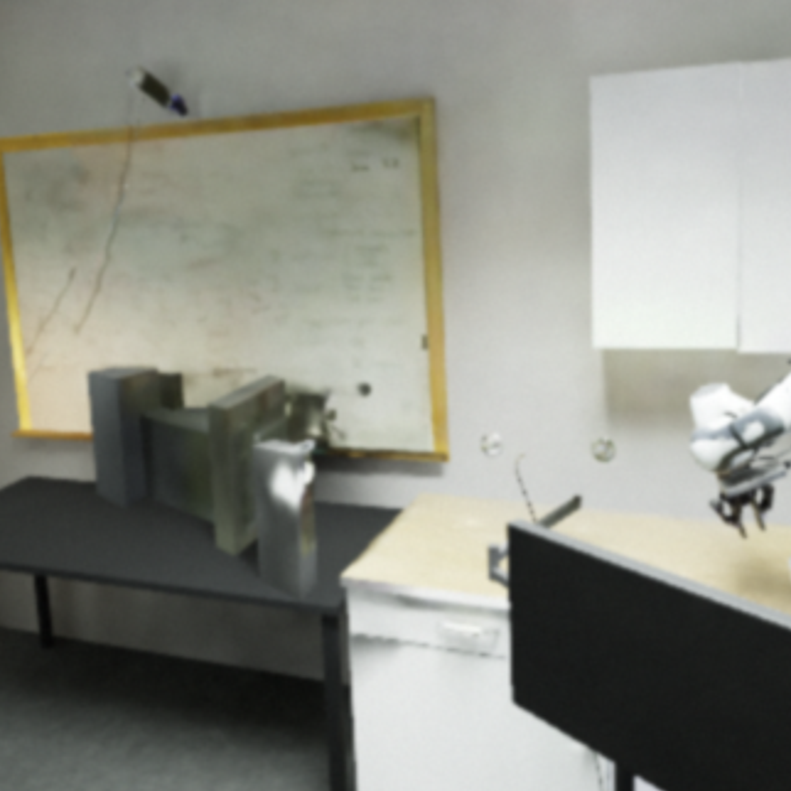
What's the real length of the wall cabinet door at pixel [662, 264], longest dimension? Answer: About 0.75 m, I think.
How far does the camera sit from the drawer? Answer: Looks like 2.15 m.
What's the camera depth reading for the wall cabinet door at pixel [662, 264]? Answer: Looks like 2.47 m.
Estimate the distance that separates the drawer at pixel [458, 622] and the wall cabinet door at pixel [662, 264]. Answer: approx 1.11 m
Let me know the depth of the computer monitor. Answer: It's roughly 1.14 m from the lens.
